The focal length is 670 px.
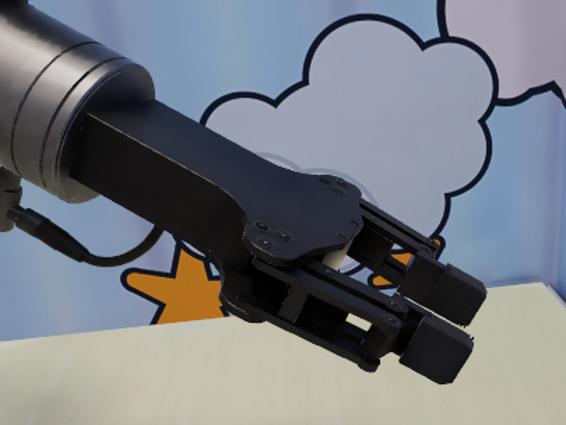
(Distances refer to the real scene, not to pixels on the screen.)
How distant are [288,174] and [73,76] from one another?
0.263ft

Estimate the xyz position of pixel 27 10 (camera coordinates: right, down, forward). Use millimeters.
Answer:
(-89, -70, 255)

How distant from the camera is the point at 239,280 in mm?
220

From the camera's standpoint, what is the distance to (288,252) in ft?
0.663

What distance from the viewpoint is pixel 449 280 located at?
0.244 metres

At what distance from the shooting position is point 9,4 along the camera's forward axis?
253 millimetres

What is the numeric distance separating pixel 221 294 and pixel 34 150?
8.2cm

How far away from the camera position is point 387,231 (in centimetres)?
25.5

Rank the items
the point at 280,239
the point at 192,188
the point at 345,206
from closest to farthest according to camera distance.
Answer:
1. the point at 280,239
2. the point at 192,188
3. the point at 345,206

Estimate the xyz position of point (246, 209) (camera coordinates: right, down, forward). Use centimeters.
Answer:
(-1.1, -0.1, 21.7)

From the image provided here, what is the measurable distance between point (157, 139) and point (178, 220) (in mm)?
29

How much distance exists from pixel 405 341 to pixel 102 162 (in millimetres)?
119

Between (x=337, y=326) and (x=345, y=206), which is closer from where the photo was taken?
(x=337, y=326)

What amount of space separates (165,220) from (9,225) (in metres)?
0.086

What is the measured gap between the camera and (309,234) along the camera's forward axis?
8.61 inches

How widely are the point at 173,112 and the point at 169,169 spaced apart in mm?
45

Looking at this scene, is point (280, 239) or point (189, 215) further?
point (189, 215)

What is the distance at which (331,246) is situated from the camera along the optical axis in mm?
218

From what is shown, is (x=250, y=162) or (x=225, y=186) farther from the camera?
(x=250, y=162)

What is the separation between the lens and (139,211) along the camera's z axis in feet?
0.781

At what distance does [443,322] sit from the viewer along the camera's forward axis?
8.24 inches

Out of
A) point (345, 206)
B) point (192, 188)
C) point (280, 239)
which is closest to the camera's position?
point (280, 239)

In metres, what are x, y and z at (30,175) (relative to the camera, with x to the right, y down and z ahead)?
(-0.087, -0.012, 0.247)
